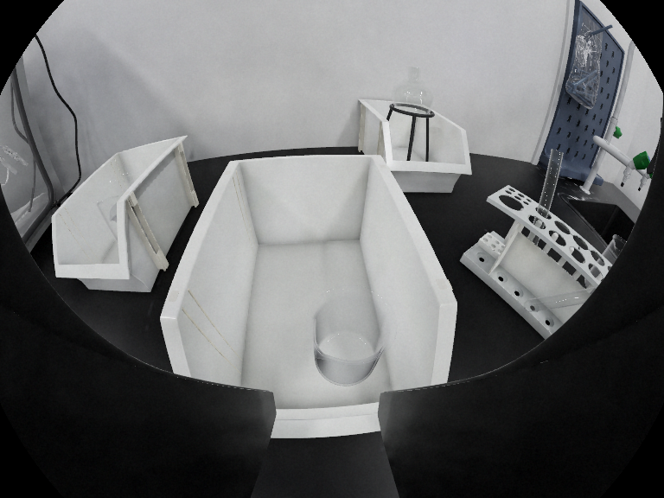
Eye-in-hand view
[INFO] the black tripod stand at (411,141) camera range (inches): 14.2
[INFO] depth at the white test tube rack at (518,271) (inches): 9.8
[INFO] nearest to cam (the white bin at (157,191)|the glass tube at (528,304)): glass tube
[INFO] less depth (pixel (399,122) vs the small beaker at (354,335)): small beaker at (354,335)
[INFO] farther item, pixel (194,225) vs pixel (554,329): pixel (194,225)
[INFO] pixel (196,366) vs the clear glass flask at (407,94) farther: clear glass flask at (407,94)
